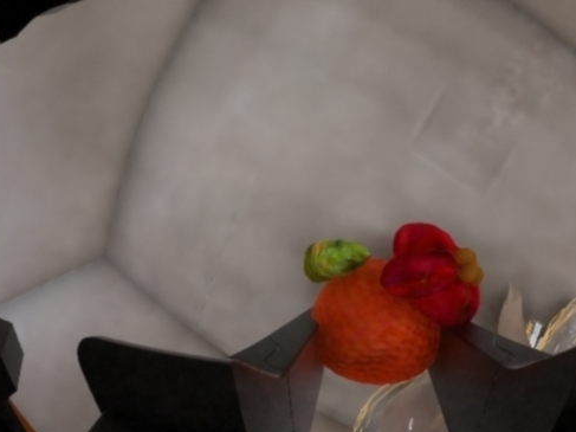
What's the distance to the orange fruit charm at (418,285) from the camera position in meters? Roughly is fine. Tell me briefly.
Maybe 0.07 meters.
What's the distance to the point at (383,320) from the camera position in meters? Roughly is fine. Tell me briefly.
Maybe 0.07 meters.
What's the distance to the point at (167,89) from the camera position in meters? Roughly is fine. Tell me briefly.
Maybe 0.13 meters.
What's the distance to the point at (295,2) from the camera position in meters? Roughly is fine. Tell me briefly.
Maybe 0.11 meters.
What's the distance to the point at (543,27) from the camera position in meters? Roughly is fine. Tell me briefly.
Maybe 0.08 meters.
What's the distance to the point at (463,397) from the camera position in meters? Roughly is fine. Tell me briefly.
Maybe 0.06 meters.
